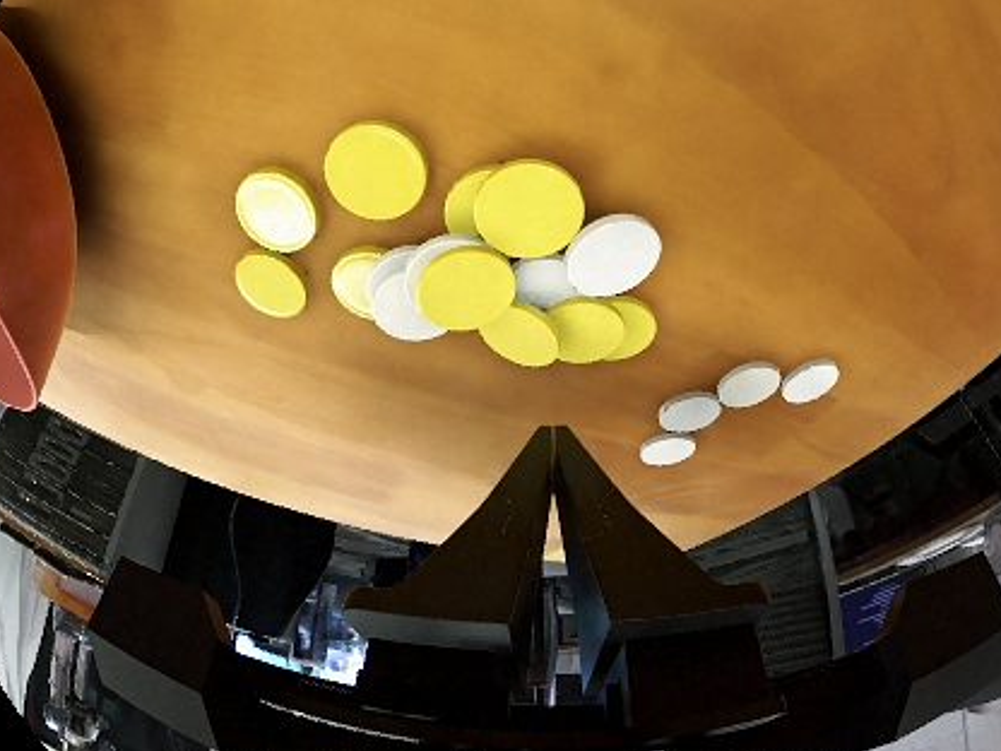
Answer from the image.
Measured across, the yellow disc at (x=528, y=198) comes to 0.028 m.
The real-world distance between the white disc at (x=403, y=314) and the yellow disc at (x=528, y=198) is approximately 0.053 m.
